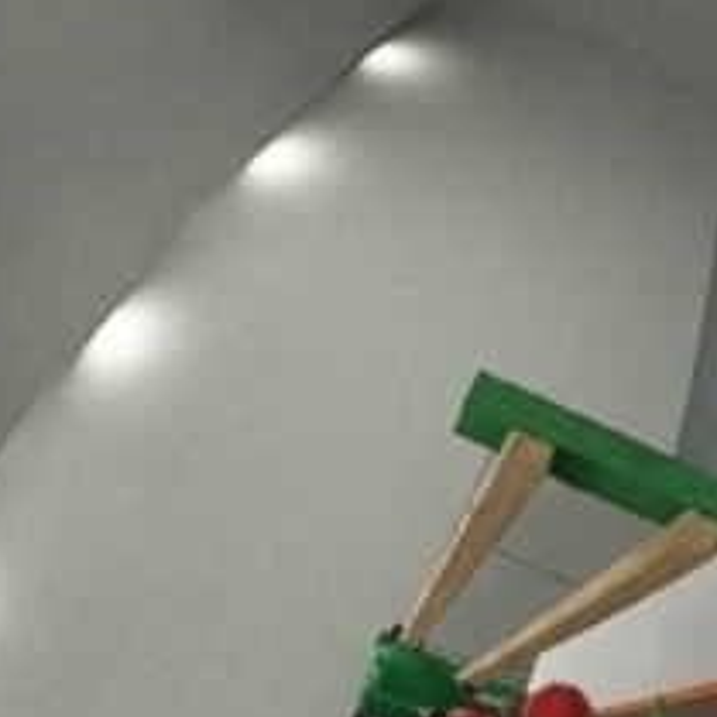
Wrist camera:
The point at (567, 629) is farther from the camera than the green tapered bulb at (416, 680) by 0.040 m.
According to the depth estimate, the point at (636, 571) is 0.143 m from the camera.
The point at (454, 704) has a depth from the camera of 0.155 m.
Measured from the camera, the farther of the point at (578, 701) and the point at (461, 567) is the point at (461, 567).
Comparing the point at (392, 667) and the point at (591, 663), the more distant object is the point at (591, 663).
